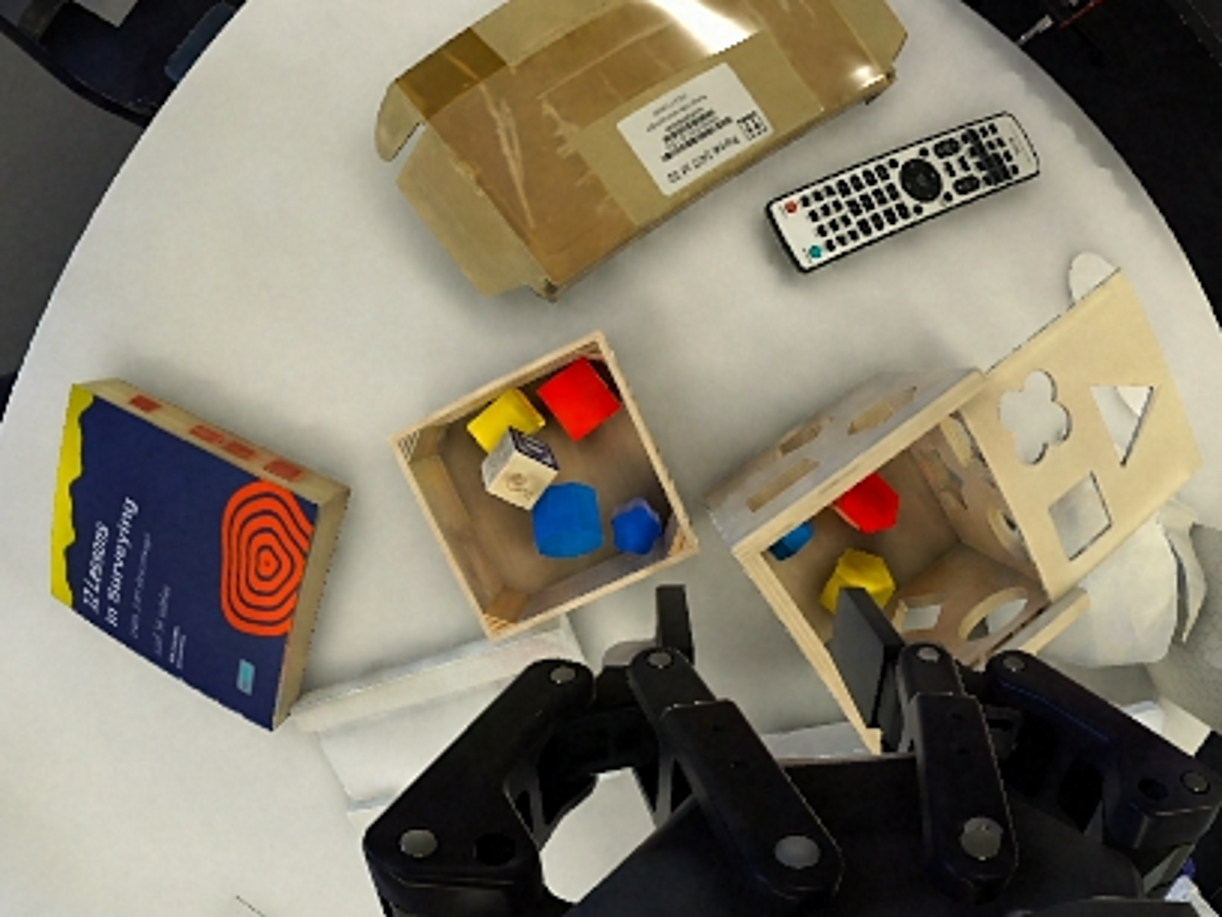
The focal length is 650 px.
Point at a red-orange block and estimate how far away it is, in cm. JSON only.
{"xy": [573, 403], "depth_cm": 37.5}
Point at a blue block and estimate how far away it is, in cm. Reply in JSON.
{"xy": [576, 507], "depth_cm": 35.4}
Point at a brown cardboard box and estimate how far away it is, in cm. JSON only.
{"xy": [621, 103], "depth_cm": 30.1}
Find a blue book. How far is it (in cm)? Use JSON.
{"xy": [184, 489], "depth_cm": 36.2}
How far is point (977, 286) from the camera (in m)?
0.375
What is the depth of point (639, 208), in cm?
32.6
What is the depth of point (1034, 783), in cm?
11.2
